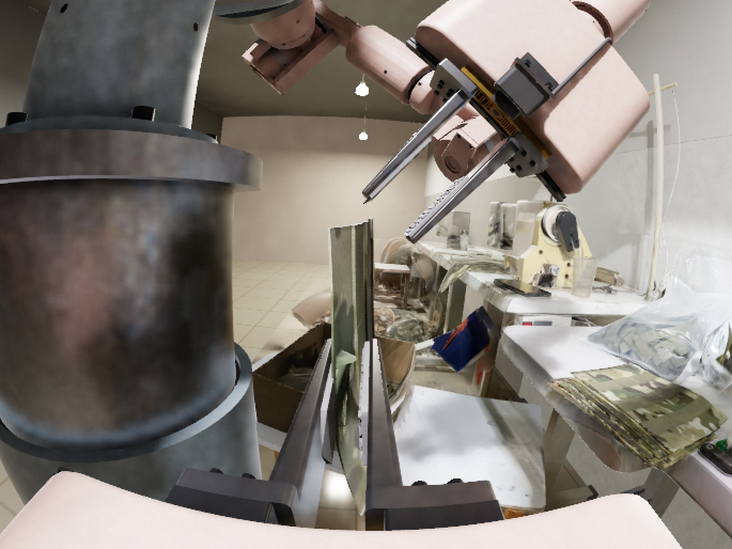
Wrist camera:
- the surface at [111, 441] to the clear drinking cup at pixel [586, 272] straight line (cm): 87.5
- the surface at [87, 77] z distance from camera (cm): 9.5
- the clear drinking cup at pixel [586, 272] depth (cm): 71.5
